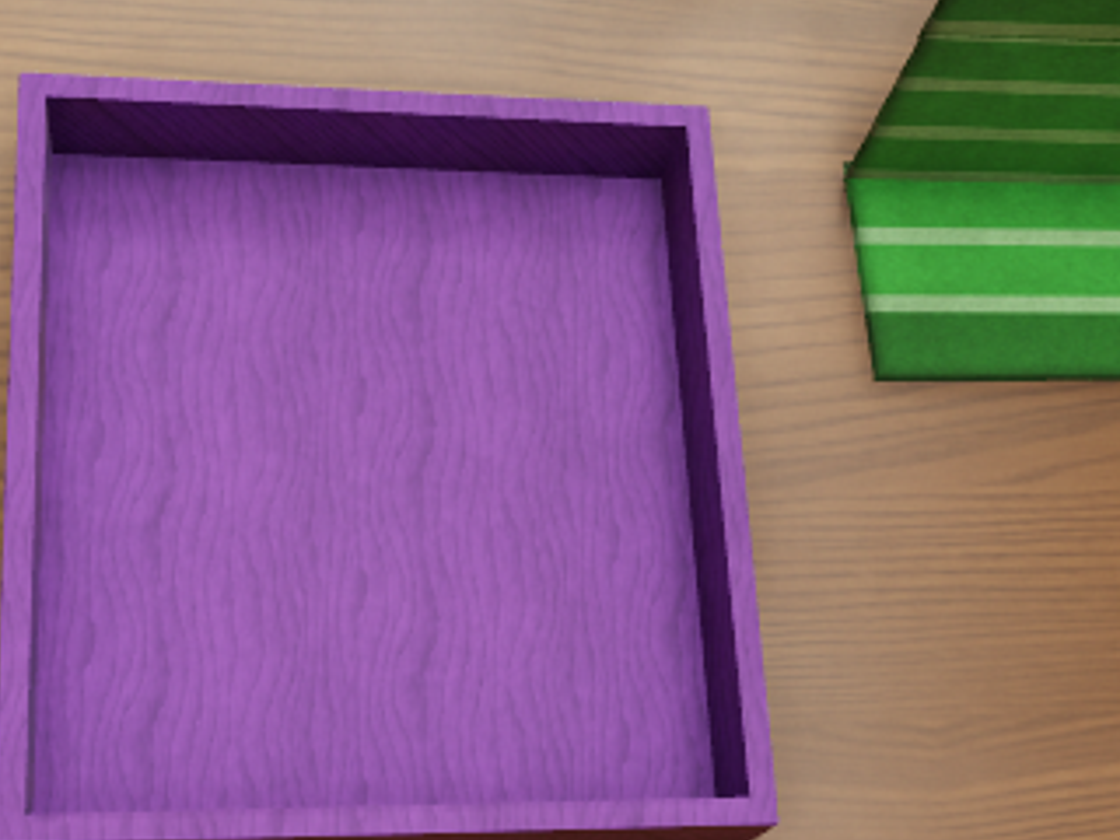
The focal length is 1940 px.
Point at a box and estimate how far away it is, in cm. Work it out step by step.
Pixel: (316, 467)
Edge pixels: (7, 470), (744, 470)
Apparent size = 744 - 7 = 737 px
Real size: about 21.6 cm
Distance = focal length * real size / apparent size = 1940 * 21.6 / 737 = 56.9 cm
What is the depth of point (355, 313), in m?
0.622
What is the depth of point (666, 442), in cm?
62.7
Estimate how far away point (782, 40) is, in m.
0.694
